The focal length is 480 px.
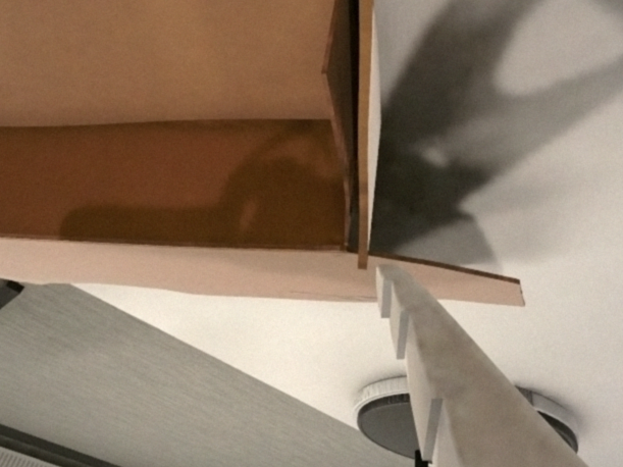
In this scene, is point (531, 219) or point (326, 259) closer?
point (326, 259)

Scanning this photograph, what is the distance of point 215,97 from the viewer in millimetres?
192

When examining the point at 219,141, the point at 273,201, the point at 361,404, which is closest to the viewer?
the point at 273,201

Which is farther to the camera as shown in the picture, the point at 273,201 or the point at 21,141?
the point at 21,141

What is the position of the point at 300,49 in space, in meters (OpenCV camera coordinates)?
(-0.004, -0.067, 0.167)

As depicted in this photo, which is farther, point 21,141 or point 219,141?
point 21,141

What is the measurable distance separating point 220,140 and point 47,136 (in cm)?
8.9

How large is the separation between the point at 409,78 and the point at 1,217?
0.169 metres

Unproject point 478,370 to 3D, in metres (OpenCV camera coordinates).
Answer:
(0.027, 0.022, 0.082)

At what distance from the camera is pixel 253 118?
19.8cm

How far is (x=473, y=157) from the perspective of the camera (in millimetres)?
198

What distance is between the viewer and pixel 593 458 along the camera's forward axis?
1.507ft

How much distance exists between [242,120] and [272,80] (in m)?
0.026

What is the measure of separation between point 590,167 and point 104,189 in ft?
0.639

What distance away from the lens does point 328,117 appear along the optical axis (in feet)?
0.625

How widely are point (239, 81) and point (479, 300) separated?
0.147m

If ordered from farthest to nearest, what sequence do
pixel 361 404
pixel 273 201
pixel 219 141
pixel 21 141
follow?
pixel 361 404
pixel 21 141
pixel 219 141
pixel 273 201

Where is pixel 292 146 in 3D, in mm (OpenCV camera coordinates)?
(-8, -35, 185)

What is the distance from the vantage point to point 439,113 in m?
0.183

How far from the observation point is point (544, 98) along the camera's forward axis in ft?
0.555

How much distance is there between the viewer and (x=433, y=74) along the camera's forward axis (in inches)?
6.66

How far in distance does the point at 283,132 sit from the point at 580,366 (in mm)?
262

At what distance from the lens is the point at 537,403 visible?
36.2cm
